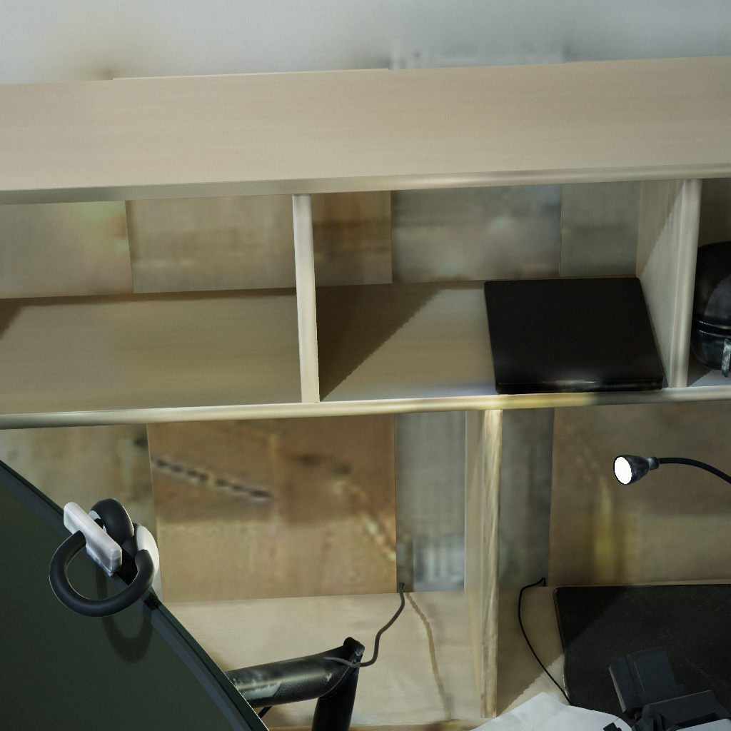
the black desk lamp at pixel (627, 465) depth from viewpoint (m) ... 2.13
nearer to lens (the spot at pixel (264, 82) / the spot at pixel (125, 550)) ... spot at pixel (125, 550)
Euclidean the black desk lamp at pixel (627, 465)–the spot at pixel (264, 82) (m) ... 0.57
